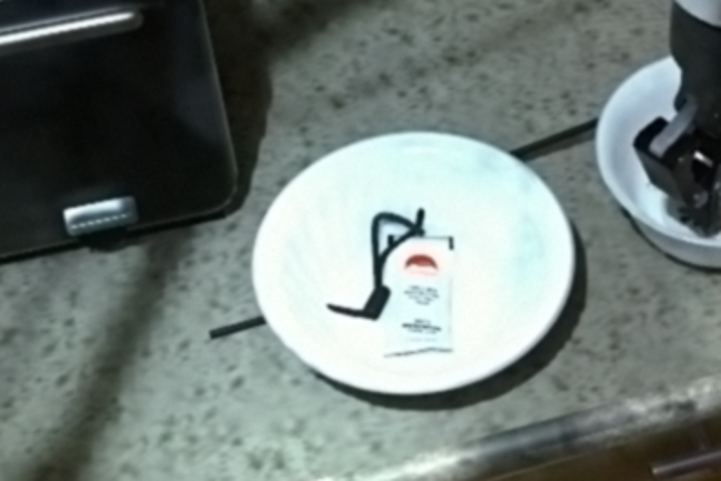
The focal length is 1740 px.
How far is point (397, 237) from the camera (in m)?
1.028
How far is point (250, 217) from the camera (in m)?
1.049
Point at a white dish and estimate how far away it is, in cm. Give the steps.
Location: (514, 252)
Opposite edges: (251, 262), (574, 262)
Size in pixels = 574 - 251 = 323 px
Physical size ≈ 18.1 cm
Depth = focal length · physical size / size in pixels = 1740 · 18.1 / 323 = 97.5 cm
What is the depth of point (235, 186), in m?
1.032
